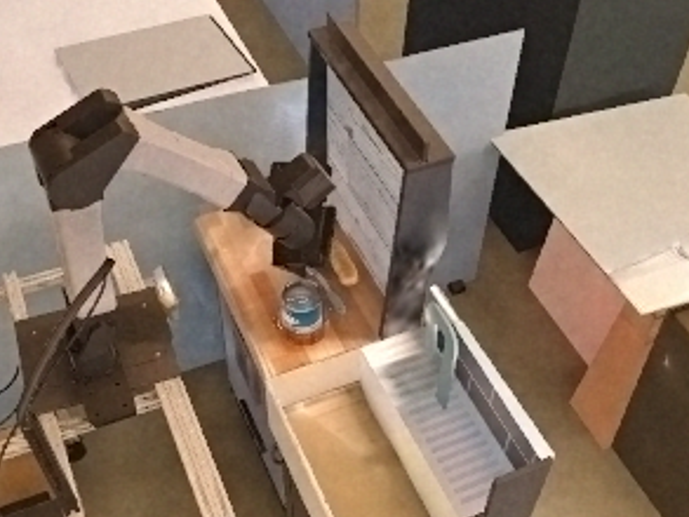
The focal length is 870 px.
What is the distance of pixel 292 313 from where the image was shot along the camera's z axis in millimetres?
1367

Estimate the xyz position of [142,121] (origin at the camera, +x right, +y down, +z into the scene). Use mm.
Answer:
(-239, -160, 1044)

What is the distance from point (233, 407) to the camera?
1961 millimetres

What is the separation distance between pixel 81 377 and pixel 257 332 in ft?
0.987

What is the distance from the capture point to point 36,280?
1467 mm

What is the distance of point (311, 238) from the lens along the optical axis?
1.309 m

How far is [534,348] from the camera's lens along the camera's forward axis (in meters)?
2.091

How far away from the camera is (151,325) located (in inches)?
53.77

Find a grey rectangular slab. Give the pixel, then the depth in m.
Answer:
[184,48], 1.667 m

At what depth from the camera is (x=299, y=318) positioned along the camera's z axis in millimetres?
1371

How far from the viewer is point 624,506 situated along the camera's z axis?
5.917ft

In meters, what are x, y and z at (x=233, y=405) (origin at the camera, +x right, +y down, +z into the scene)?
(-0.253, 0.340, 1.966)

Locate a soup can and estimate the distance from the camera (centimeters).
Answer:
[306,306], 137.5 centimeters
